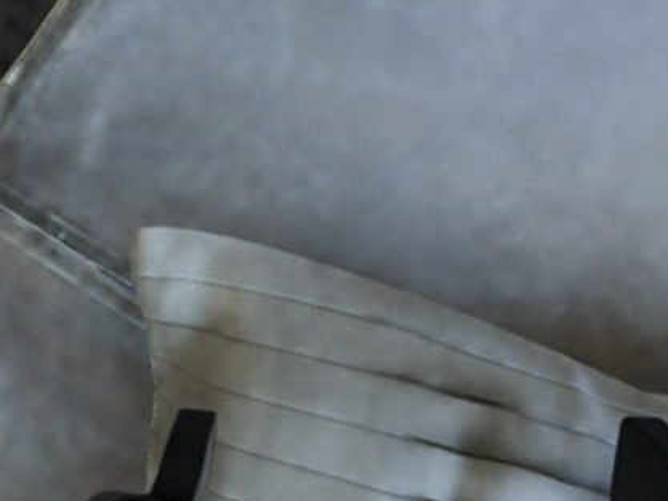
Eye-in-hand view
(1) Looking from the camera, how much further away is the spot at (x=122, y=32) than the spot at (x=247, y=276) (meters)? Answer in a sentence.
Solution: Behind the spot at (x=247, y=276), at a greater camera distance, sits the spot at (x=122, y=32), by 0.080 meters.
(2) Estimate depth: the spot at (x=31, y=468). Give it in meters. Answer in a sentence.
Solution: The depth of the spot at (x=31, y=468) is 0.277 meters.
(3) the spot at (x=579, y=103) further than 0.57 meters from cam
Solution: No
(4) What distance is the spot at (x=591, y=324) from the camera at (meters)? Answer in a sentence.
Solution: The spot at (x=591, y=324) lies at roughly 0.284 meters from the camera.
